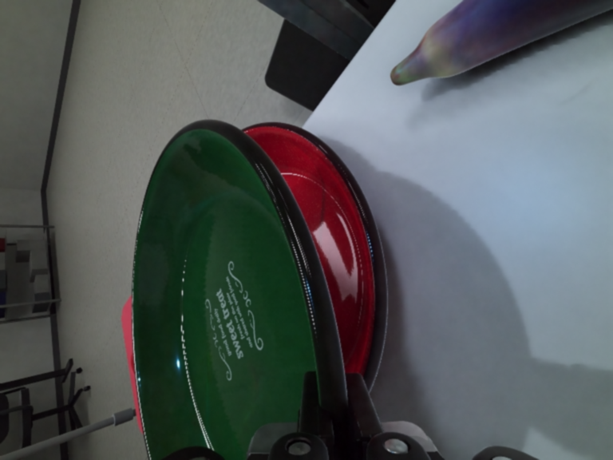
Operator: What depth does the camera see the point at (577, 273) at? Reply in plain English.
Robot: Looking through the camera, the point at (577, 273) is about 14.1 cm away.
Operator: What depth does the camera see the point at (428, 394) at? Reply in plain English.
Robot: Looking through the camera, the point at (428, 394) is about 18.8 cm away.
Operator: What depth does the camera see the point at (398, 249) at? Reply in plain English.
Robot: Looking through the camera, the point at (398, 249) is about 20.2 cm away.
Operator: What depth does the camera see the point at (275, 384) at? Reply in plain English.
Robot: Looking through the camera, the point at (275, 384) is about 14.9 cm away.
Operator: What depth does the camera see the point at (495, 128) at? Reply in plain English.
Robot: Looking through the camera, the point at (495, 128) is about 16.5 cm away.
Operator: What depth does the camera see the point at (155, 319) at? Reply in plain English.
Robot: Looking through the camera, the point at (155, 319) is about 24.9 cm away.
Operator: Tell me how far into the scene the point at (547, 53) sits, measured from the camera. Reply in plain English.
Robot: By my estimate, the point at (547, 53) is 15.0 cm from the camera.
